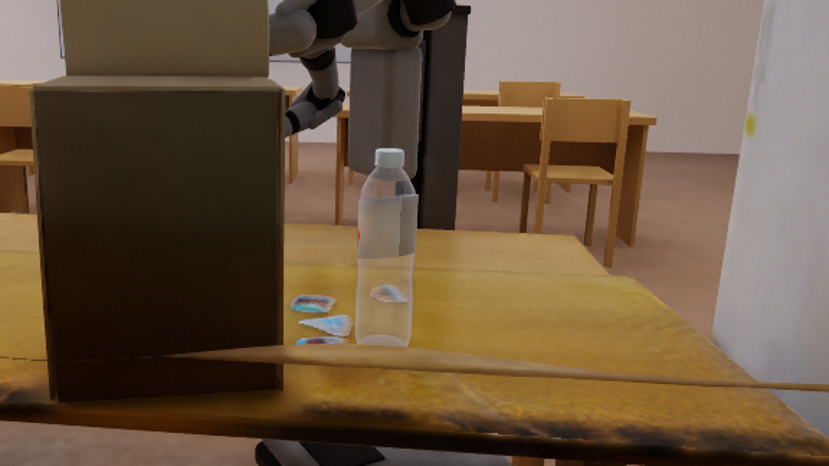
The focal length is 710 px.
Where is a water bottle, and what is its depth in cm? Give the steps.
Location: (387, 311)
Endpoints: (357, 254), (414, 257)
Span in the image = sqrt((414 - 357)^2 + (257 - 254)^2) = 57 px
True span: about 6.3 cm
Distance = focal length * true span / span in the image = 710 * 6.3 / 57 = 78.5 cm
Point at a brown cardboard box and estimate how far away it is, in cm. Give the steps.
Location: (140, 168)
Endpoints: (36, 186), (284, 173)
Span in the image = sqrt((284 - 36)^2 + (186 - 173)^2) = 248 px
True span: about 22.8 cm
Distance = focal length * true span / span in the image = 710 * 22.8 / 248 = 65.3 cm
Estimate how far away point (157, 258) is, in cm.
66.4
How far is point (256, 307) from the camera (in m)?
0.690
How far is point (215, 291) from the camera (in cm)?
68.0
